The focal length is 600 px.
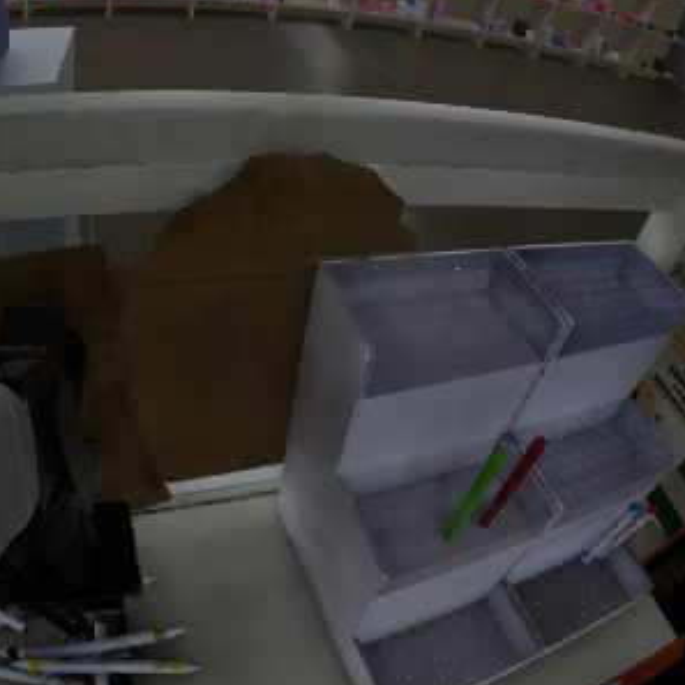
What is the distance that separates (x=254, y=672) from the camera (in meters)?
0.462

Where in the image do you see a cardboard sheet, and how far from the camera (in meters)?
(243, 328), 0.405 meters

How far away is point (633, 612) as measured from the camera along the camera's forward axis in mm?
544

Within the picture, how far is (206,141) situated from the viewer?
0.303 m

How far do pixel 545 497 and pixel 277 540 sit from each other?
0.266 meters

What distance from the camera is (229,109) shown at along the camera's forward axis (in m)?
0.293

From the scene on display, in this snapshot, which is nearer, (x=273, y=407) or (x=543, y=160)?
(x=543, y=160)

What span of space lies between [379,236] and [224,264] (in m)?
0.101

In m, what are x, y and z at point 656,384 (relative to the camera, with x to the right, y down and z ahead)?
(0.336, 0.049, 0.583)

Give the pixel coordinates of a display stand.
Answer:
(439, 344)

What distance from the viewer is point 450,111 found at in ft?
1.135

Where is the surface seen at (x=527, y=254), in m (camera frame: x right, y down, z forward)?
(0.143, -0.068, 0.446)

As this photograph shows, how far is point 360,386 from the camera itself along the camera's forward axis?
0.343m

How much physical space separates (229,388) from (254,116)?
0.705 ft

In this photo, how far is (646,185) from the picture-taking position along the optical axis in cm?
43.4

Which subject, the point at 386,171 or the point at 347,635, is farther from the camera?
the point at 347,635

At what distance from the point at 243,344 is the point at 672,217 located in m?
0.393

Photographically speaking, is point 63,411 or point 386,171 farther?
point 386,171

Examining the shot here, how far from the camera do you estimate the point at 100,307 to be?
1.188 ft
